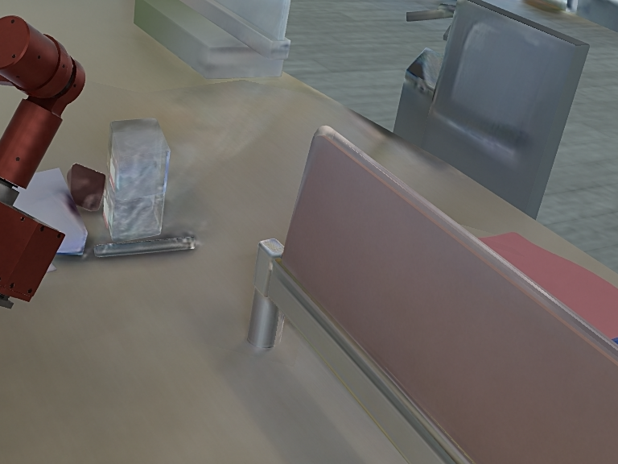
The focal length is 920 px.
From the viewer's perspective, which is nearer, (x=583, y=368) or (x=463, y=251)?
(x=583, y=368)

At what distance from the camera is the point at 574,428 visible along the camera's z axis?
2.323 feet

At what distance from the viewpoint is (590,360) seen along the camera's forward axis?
687mm

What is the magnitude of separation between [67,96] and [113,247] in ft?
1.336

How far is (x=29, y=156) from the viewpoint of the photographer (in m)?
0.895

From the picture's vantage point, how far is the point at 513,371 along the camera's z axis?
2.489 ft

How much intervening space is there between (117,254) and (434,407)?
0.591 metres

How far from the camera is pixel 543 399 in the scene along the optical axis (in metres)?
0.733

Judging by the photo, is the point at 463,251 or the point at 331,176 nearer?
the point at 463,251

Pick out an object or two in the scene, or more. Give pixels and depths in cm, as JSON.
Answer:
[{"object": "pink desk screen", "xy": [379, 270], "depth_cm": 90.6}, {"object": "thin translucent rod", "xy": [106, 250], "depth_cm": 127.4}, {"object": "translucent plastic box", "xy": [138, 188], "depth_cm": 129.7}]

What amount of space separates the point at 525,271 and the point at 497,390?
1.349 ft

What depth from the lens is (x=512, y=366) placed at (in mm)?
760

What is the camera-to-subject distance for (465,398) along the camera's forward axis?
814 millimetres

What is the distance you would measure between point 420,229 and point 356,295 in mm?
131

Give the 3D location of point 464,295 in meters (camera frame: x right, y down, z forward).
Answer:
(0.136, 0.055, 0.801)

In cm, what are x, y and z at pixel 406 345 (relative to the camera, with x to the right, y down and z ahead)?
(9.4, 10.8, 88.0)

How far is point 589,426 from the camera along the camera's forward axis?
69.5cm

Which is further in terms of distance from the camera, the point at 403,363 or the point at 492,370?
the point at 403,363
